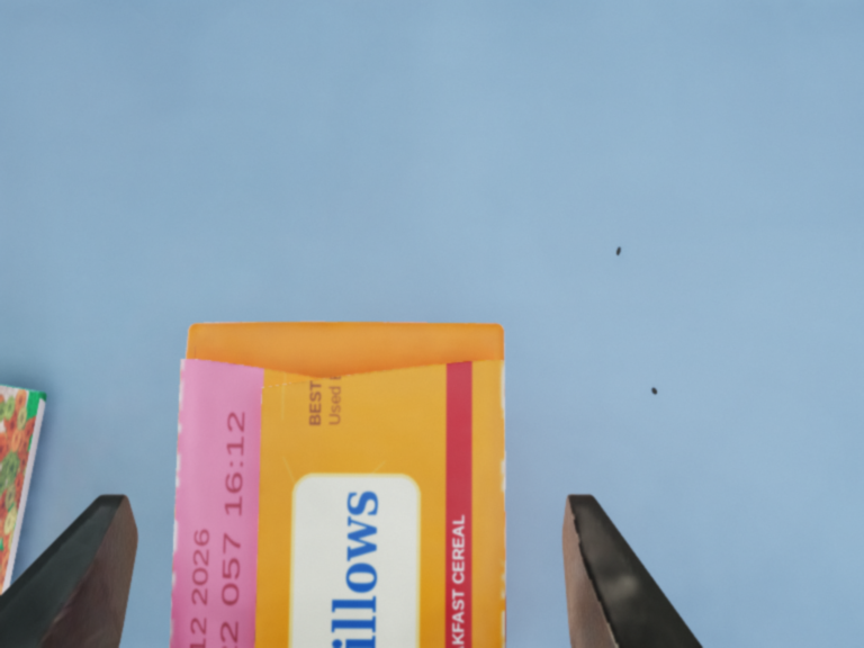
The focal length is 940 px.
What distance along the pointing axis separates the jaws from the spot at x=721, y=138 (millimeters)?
140 millimetres
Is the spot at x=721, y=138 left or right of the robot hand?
right
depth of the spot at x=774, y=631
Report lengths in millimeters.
237 millimetres
